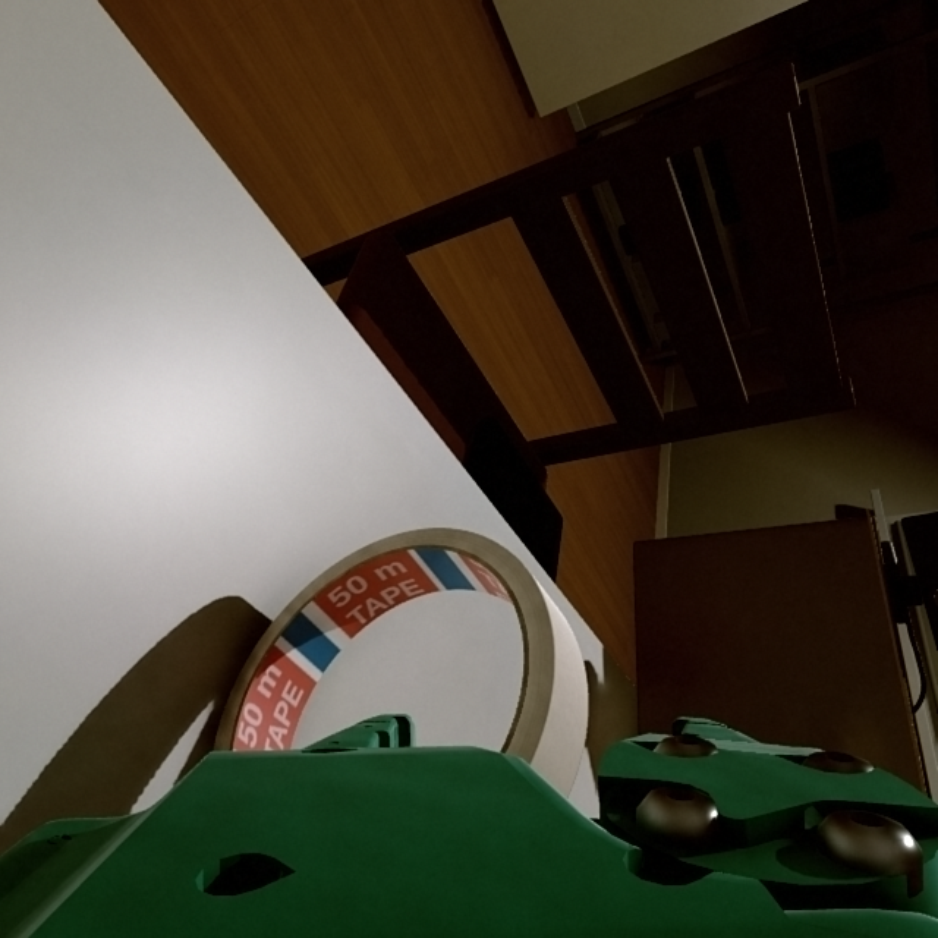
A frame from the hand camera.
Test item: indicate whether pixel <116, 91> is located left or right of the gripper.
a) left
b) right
a)

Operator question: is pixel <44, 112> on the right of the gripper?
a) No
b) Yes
a)

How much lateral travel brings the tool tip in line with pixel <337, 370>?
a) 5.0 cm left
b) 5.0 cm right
a)

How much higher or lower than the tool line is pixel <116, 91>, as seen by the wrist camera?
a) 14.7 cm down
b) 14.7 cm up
b)

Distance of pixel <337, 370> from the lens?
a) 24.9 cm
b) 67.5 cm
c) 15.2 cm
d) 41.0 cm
a)

